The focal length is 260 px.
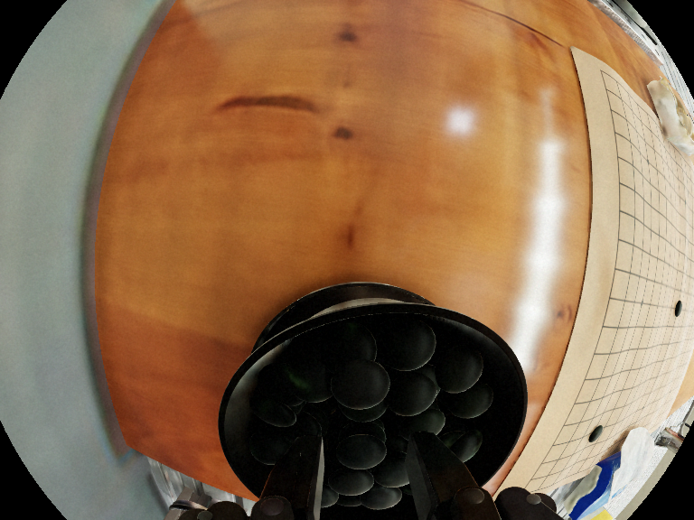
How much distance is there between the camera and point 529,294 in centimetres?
13.5

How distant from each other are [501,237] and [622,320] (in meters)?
0.151

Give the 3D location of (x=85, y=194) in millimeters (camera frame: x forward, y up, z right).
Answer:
(115, 46, -183)

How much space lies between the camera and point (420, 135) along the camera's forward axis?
129mm

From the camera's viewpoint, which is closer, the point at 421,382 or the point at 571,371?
the point at 421,382

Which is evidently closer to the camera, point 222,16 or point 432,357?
point 432,357

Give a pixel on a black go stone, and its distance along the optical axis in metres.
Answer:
[341,478], 0.087 metres

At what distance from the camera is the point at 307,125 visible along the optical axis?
0.421ft

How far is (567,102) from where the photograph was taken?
0.408 feet

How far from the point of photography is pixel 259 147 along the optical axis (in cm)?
12.9

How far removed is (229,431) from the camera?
0.082 m

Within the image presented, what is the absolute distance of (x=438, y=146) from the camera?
0.423 ft

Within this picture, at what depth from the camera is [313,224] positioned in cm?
13.2

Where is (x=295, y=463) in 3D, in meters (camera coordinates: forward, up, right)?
(0.064, -0.064, -0.016)

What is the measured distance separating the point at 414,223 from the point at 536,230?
0.267 feet

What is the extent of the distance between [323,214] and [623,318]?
250 millimetres

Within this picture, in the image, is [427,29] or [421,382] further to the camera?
[427,29]

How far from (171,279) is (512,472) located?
0.308 meters
